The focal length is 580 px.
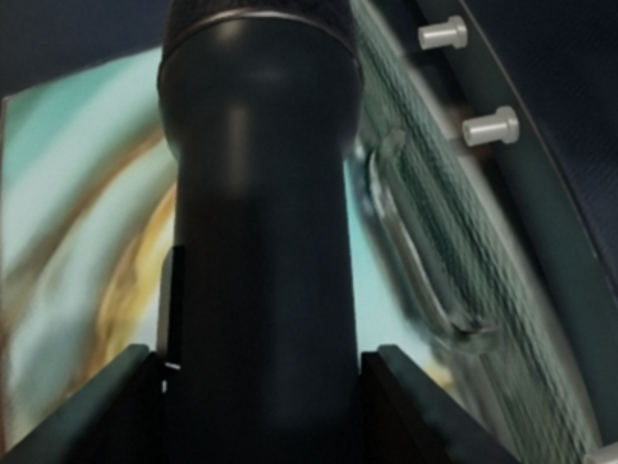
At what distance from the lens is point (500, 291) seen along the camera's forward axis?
0.779 ft

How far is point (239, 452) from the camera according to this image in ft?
0.259

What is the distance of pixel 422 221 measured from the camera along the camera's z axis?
1.072 feet

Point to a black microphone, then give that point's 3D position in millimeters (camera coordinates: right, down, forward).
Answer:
(242, 160), at (-12, -13, 102)

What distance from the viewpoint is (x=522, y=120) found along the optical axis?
197 millimetres

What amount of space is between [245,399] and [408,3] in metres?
0.260

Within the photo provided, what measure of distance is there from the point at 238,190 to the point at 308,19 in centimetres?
4.1

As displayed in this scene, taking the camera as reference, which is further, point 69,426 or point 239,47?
point 239,47

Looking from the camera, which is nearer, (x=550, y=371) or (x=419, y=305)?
(x=550, y=371)

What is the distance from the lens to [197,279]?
9.5cm

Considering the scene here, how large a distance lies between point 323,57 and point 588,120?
12.3 centimetres

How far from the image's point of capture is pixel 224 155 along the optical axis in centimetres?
10.3

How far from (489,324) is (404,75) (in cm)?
12.7

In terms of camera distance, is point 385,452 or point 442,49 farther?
point 442,49

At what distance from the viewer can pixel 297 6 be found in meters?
0.114

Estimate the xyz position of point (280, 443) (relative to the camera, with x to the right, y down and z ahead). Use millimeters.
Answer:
(-4, 31, 80)

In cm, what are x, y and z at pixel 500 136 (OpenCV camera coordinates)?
(7.2, -3.5, 20.6)

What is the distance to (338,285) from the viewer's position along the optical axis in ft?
0.323
